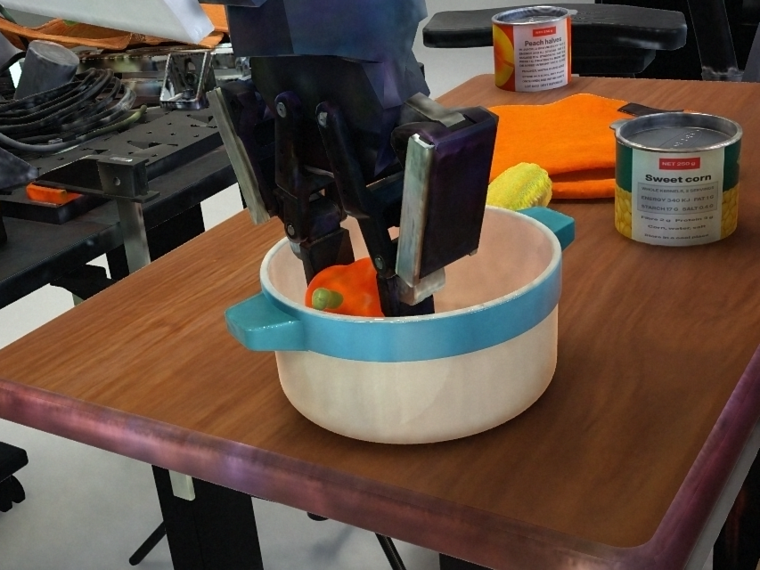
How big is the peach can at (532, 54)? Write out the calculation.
Physical size ≈ 6.3 cm
Endpoints: (493, 57), (571, 52)
Size in pixels = √((571 - 493)² + (57 - 52)²) = 78 px
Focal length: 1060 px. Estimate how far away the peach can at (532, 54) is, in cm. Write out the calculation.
Distance = focal length × physical size / size in pixels = 1060 × 6.3 / 78 = 85.6 cm
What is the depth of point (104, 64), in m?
0.989
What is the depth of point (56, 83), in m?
0.886
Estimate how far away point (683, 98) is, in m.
0.816
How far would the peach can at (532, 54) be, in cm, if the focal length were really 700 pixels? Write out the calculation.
Distance = focal length × physical size / size in pixels = 700 × 6.3 / 78 = 56.5 cm
